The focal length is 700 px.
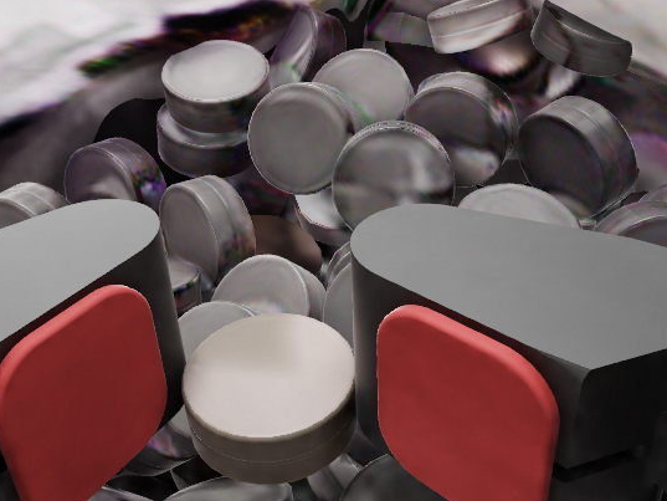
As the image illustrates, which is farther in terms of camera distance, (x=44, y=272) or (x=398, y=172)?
(x=398, y=172)

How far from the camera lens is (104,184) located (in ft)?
0.701

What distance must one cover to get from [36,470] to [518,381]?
2.83 inches

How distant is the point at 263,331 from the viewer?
143 millimetres

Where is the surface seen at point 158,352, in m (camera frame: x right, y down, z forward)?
(-0.031, 0.018, 0.123)

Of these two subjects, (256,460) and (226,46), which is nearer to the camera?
(256,460)

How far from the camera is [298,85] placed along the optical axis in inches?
7.95

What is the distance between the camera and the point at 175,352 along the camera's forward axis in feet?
0.435

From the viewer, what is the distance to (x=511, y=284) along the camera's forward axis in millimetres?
104

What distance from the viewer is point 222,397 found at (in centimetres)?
12.9

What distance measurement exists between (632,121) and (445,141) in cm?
7.4

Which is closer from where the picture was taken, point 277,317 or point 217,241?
point 277,317

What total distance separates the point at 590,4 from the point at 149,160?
144mm

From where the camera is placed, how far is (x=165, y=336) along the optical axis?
128mm

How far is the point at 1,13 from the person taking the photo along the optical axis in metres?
0.187

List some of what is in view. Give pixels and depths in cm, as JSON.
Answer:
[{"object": "round cap", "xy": [247, 390], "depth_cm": 13.0}]

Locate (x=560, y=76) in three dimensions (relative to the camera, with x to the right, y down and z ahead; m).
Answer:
(0.078, -0.060, 0.239)

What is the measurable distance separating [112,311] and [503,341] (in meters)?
0.060
